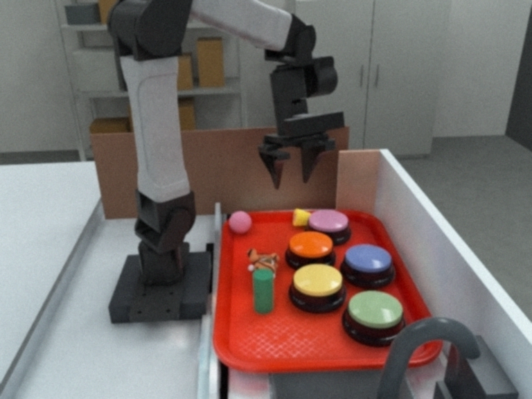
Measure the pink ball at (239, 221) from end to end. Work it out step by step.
Real span ≈ 4.0 cm
Edges: (232, 229), (247, 214)
Apparent span = √((247 − 232)² + (229 − 214)²) = 21 px
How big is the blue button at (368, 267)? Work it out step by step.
Real span ≈ 8.3 cm
Edges: (339, 267), (393, 267)
Apparent span = 393 − 339 = 54 px
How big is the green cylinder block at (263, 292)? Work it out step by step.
Real span ≈ 6.6 cm
Edges: (263, 268), (263, 314)
Apparent span = 314 − 268 = 46 px
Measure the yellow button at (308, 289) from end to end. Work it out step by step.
Real span ≈ 8.6 cm
Edges: (288, 289), (346, 289)
Apparent span = 346 − 288 = 58 px
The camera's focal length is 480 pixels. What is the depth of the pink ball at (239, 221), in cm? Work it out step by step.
Distance from the camera = focal length × real span ÷ apparent span = 480 × 4.0 ÷ 21 = 91.4 cm
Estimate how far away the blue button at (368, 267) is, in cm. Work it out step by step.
Distance from the camera = focal length × real span ÷ apparent span = 480 × 8.3 ÷ 54 = 73.8 cm
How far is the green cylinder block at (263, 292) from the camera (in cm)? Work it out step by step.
Distance from the camera = focal length × real span ÷ apparent span = 480 × 6.6 ÷ 46 = 68.9 cm
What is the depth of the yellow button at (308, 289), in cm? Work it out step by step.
Distance from the camera = focal length × real span ÷ apparent span = 480 × 8.6 ÷ 58 = 71.2 cm
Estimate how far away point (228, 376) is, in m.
0.63
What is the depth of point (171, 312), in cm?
67.5
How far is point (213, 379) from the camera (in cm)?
57.5
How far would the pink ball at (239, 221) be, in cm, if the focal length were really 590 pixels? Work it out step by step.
Distance from the camera = focal length × real span ÷ apparent span = 590 × 4.0 ÷ 21 = 112.4 cm
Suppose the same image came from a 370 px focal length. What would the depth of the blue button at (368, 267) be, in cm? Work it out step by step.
Distance from the camera = focal length × real span ÷ apparent span = 370 × 8.3 ÷ 54 = 56.9 cm
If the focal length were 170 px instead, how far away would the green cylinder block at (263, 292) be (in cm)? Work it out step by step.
Distance from the camera = focal length × real span ÷ apparent span = 170 × 6.6 ÷ 46 = 24.4 cm
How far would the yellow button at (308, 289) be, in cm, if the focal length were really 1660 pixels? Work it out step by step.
Distance from the camera = focal length × real span ÷ apparent span = 1660 × 8.6 ÷ 58 = 246.1 cm
